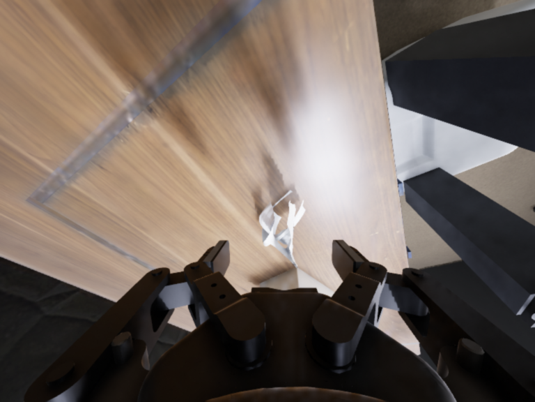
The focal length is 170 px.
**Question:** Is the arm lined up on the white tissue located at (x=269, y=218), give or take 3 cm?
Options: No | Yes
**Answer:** Yes

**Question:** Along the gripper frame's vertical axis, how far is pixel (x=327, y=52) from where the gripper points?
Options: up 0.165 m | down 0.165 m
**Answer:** up 0.165 m

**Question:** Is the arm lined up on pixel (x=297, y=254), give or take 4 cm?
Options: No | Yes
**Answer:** No

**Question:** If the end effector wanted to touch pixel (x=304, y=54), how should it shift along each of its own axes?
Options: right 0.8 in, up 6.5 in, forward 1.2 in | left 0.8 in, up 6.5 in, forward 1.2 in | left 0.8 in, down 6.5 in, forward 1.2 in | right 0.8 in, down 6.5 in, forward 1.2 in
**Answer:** right 0.8 in, up 6.5 in, forward 1.2 in

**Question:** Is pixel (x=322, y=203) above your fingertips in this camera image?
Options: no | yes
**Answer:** yes

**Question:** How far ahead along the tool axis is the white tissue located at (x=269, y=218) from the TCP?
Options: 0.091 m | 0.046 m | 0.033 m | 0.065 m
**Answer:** 0.065 m

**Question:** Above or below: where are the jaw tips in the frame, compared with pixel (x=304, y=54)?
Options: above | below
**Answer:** below

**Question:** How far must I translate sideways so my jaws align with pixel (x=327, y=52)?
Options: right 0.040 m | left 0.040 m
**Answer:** right 0.040 m

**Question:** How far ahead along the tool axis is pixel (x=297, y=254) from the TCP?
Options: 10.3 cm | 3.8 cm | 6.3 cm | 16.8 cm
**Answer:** 16.8 cm

